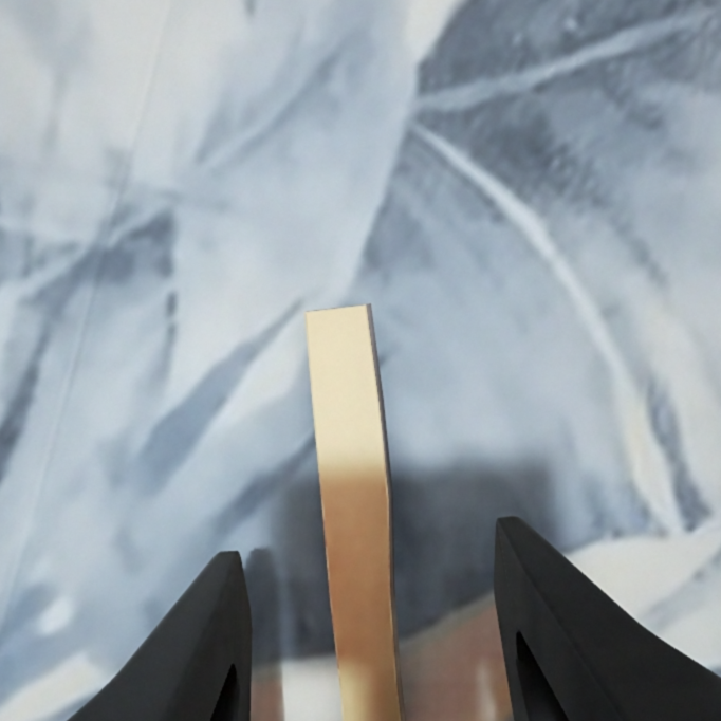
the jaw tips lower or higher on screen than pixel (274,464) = lower
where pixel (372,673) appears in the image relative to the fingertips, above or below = below
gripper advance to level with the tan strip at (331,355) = 30 mm
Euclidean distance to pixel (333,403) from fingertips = 29 mm
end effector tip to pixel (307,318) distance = 40 mm
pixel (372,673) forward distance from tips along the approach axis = 7 mm
